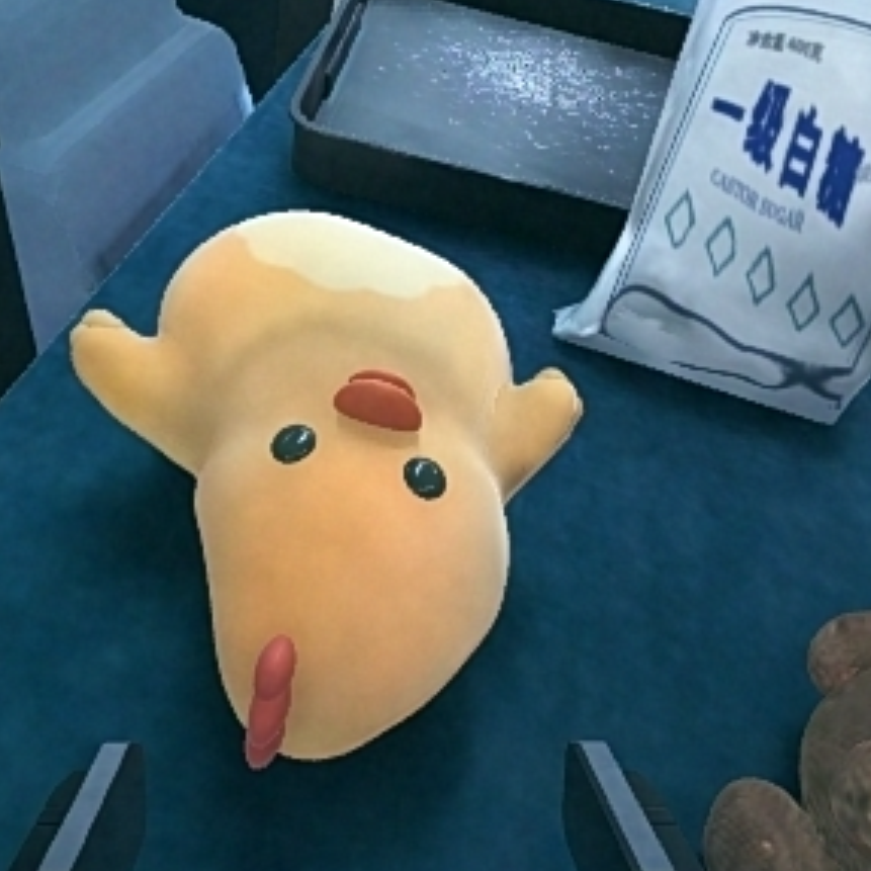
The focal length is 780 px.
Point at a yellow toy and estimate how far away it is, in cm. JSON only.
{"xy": [359, 572], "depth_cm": 19.6}
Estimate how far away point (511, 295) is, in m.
0.400
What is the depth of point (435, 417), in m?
0.224
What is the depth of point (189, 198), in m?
0.408
